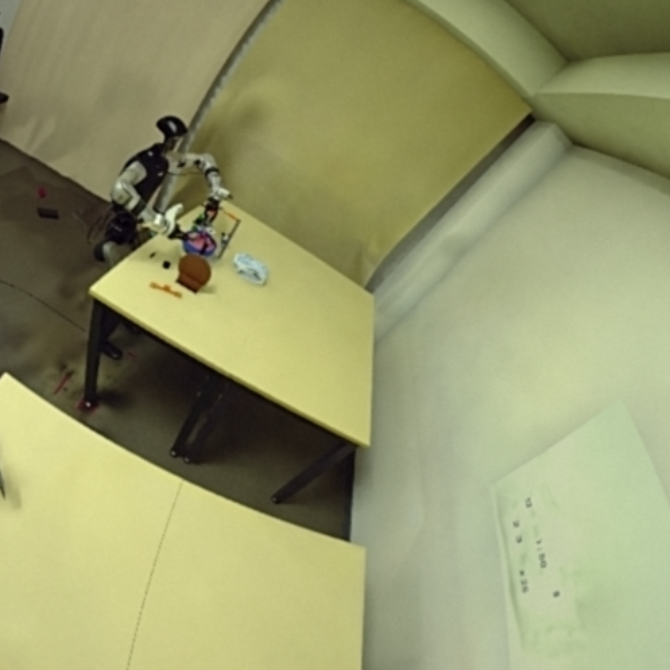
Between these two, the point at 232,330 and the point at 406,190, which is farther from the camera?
the point at 406,190

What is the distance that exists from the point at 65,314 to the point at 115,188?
115.1cm

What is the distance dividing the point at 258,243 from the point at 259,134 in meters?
0.895

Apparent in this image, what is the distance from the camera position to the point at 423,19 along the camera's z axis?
1.531 metres

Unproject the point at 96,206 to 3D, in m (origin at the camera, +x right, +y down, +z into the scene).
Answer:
(-1.983, -1.096, 2.365)

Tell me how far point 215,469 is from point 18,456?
1185mm

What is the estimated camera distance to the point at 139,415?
1.607 m

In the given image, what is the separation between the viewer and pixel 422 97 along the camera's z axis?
1852mm

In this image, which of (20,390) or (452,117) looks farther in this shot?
(452,117)

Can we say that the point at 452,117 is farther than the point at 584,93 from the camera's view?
Yes

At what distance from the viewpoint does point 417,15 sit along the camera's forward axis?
1.521m

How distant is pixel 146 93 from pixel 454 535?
3.320 metres

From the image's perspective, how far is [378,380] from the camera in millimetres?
2514

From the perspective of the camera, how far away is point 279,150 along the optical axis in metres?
2.171

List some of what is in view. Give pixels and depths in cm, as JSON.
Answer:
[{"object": "disc", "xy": [198, 274], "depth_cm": 129.3}]

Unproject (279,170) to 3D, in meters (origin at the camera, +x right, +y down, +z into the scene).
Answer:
(-0.387, -1.133, 2.247)

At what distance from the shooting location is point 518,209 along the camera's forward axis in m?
2.026

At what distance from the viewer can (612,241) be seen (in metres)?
1.198
